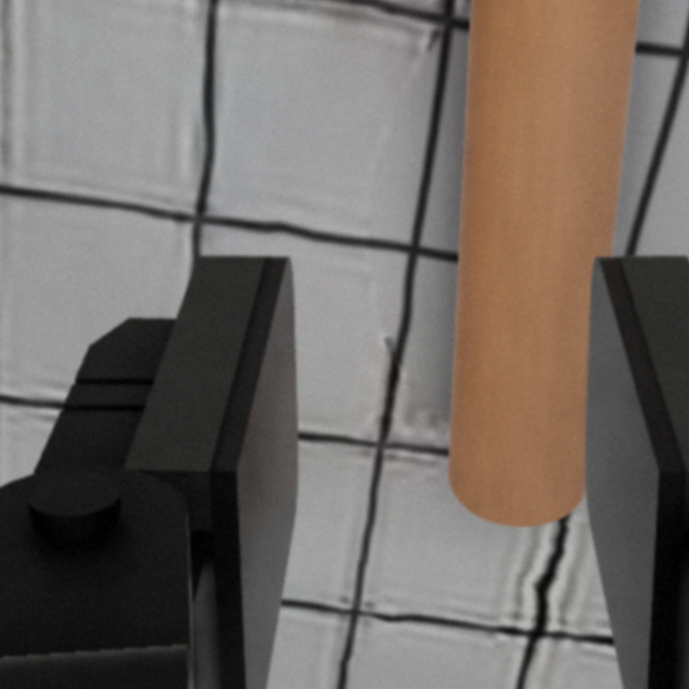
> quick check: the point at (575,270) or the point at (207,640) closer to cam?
The point at (207,640)
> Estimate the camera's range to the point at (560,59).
293 millimetres
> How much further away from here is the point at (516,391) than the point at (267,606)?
203 millimetres
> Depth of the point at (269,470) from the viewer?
131 millimetres
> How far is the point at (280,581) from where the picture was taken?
141 millimetres
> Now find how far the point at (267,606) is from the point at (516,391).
206 millimetres
